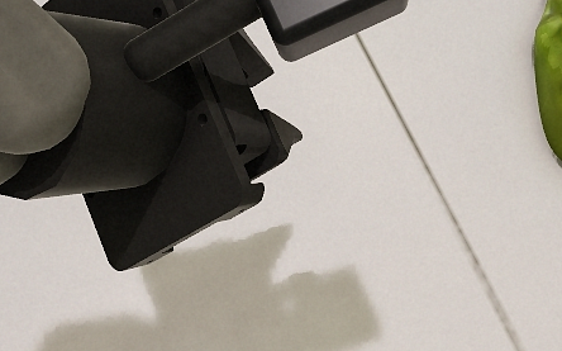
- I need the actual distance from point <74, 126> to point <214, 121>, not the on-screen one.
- 1.9 inches
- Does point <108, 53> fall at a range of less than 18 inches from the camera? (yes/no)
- Yes
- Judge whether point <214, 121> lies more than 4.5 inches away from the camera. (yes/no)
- Yes
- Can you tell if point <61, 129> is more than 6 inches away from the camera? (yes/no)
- Yes
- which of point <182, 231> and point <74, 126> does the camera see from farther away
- Point <182, 231>
